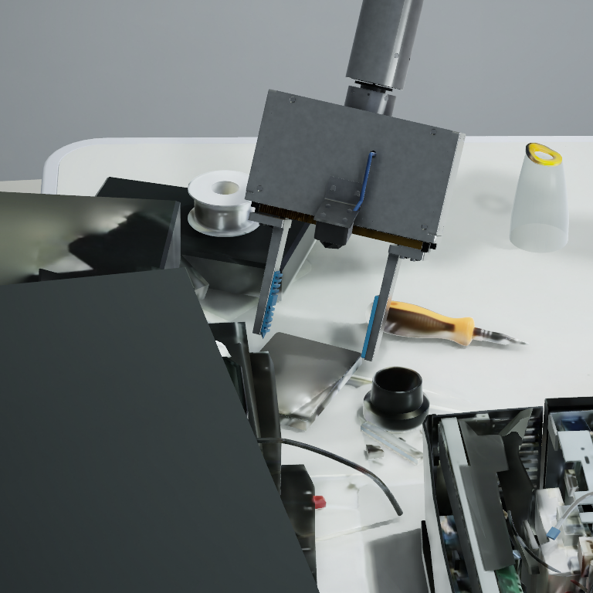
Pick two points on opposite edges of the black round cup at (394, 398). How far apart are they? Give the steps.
Physical size ≈ 4.7 cm
Opposite edges: (363, 398), (429, 398)
Size in the image = 429 - 363 = 66 px
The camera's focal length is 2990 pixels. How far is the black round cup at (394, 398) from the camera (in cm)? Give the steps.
Distance from the camera = focal length × physical size / size in the image = 2990 × 4.7 / 66 = 212.9 cm
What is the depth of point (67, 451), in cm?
145.8
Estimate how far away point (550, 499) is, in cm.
195.0
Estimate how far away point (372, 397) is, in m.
2.149
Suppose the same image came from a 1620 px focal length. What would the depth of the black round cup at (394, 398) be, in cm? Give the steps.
Distance from the camera = focal length × physical size / size in the image = 1620 × 4.7 / 66 = 115.4 cm
